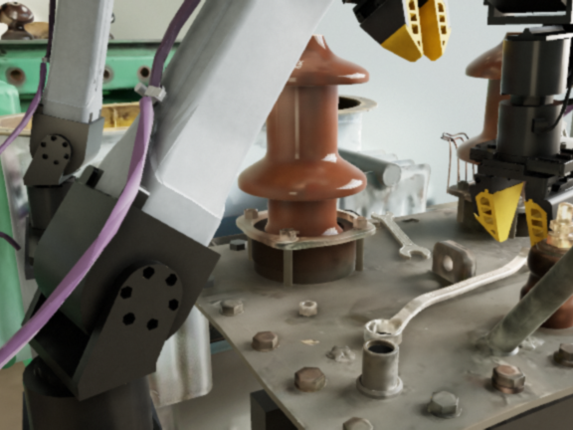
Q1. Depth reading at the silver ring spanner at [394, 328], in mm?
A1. 496 millimeters from the camera.

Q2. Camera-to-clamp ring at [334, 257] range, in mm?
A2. Maybe 606 millimeters.

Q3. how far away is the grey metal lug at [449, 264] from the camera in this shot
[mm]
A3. Looks like 619 millimeters.

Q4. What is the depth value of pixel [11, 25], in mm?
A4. It's about 1844 millimeters away.

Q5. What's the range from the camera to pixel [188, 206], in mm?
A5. Approximately 308 millimeters.

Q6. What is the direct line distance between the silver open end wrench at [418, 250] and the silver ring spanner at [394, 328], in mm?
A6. I'd say 204 millimeters.

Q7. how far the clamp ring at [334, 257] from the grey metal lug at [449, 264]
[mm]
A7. That's roughly 120 millimeters.

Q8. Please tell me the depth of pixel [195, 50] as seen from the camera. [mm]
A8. It's 320 millimeters away.

